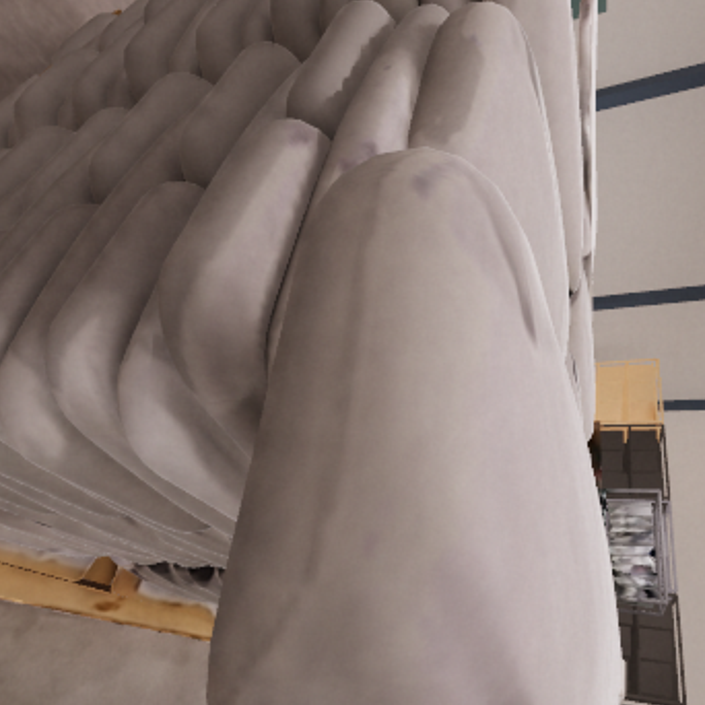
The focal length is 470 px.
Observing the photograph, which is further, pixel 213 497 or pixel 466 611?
pixel 213 497

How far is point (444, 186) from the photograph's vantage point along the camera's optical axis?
0.140 m

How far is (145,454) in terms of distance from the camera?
286mm

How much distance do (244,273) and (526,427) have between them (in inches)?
7.00

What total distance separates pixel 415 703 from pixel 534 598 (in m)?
0.035

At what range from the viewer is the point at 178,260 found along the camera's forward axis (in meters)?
0.250

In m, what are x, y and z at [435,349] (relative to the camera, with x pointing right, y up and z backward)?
(0.021, -0.001, -0.107)

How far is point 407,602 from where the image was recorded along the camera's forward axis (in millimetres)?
75

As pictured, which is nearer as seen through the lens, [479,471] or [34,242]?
[479,471]

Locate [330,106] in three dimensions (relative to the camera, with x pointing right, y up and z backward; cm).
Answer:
(-0.5, 15.8, -36.8)

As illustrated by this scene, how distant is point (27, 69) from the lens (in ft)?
3.451

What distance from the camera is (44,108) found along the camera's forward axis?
779 mm

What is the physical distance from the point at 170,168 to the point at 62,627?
882 mm

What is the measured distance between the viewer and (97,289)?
331 millimetres

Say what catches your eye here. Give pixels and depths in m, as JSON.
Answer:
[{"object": "cushion", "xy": [415, 295], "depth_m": 0.117}]

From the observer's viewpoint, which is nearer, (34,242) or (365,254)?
(365,254)

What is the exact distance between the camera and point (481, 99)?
339 millimetres

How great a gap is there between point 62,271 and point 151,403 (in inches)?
6.23
